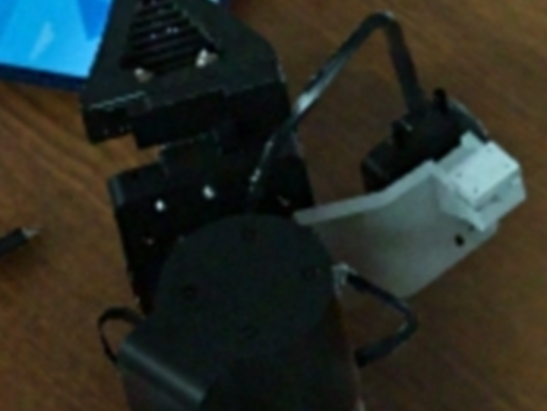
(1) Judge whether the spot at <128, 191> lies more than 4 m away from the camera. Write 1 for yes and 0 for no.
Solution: 0
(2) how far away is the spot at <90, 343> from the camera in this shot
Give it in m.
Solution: 2.22 m
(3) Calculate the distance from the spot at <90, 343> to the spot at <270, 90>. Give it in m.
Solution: 0.19 m
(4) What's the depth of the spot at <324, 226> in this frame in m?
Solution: 2.08 m
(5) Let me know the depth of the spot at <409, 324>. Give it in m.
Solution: 2.00 m
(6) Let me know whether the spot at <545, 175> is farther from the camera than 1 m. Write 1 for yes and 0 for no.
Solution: 1
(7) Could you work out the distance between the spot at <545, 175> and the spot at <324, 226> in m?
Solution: 0.17 m
